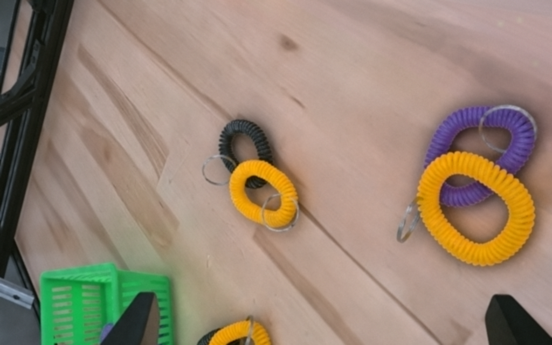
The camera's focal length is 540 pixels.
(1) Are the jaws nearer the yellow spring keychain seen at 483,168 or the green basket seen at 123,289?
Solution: the yellow spring keychain
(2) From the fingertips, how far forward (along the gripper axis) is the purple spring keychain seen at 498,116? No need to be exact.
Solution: about 12 cm
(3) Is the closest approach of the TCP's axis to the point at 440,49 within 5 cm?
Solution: no
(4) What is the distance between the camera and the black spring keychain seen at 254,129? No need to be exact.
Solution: about 37 cm
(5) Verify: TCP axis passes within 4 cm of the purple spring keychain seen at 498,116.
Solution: no
